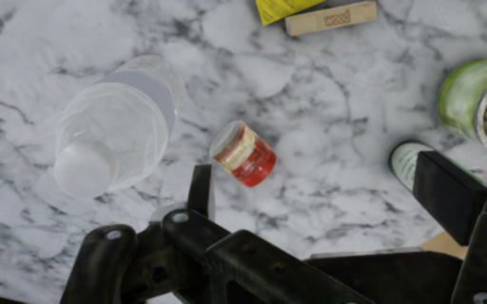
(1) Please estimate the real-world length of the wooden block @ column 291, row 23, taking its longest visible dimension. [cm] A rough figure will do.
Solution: 8 cm
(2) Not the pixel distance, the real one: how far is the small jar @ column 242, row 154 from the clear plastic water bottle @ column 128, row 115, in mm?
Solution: 154 mm
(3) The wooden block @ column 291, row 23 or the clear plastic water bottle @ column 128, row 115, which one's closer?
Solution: the clear plastic water bottle
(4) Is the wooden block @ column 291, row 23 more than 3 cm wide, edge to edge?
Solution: nope
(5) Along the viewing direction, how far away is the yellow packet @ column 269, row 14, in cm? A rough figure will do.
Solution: 33 cm
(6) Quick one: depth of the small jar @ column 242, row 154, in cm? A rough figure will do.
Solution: 34 cm
